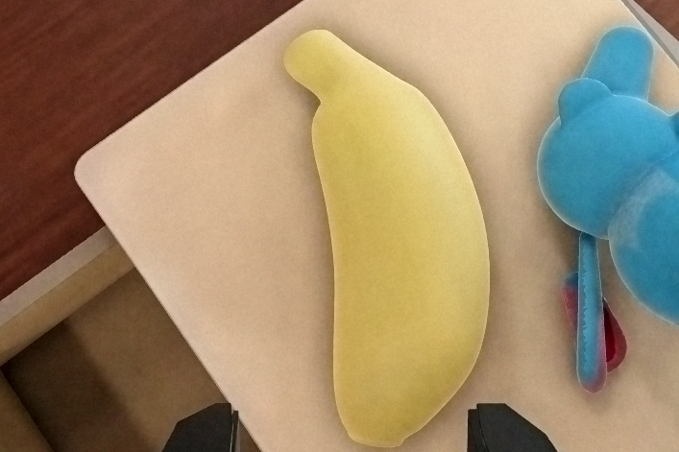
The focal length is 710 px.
alignment offset from the gripper axis to the blue plush toy (centimeters; use signs: + is right and up):
(+6.2, +4.6)
TCP vertical move in camera frame for the yellow banana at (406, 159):
up
fingertips → the point at (617, 210) (centimeters):
7.7
Up or down in image to aim the jaws at the point at (603, 180):
up
end effector lateral offset to the yellow banana (centimeters; use signs: + is right):
+1.4
